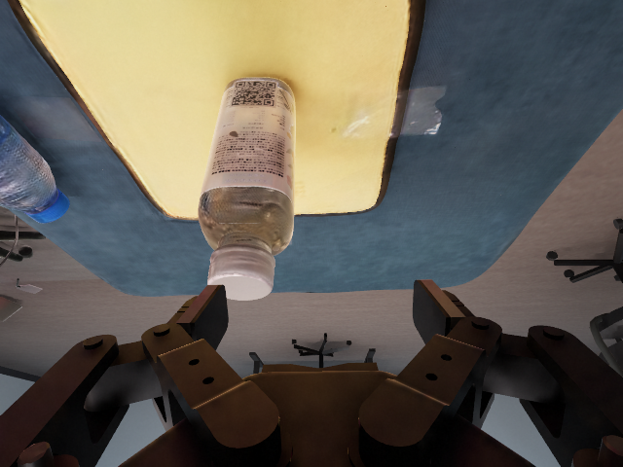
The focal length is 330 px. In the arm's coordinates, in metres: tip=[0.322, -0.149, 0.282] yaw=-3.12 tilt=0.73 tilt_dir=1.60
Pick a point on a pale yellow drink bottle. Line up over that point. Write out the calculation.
Pale yellow drink bottle: at (250, 107)
Spot straight below the gripper: (311, 67)
Error right in the image ≈ -0.047 m
Error up in the image ≈ -0.002 m
Image right, in the arm's axes = (cos(yaw), sin(yaw)) = (cos(-3.12), sin(-3.12)) = (-1.000, -0.022)
Image up, in the arm's axes = (-sin(yaw), cos(yaw)) = (0.022, -1.000)
Move = error right × image right + error up × image up = -0.047 × (-1.000, -0.022) + (-0.002) × (0.022, -1.000) = (0.047, 0.003) m
New position = tip + move = (0.322, -0.149) + (0.047, 0.003) = (0.369, -0.146) m
Distance to move = √(0.047² + 0.003²) = 0.047 m
Lined up before moving (within 0.02 m)? 0.047 ≥ 0.02, so no
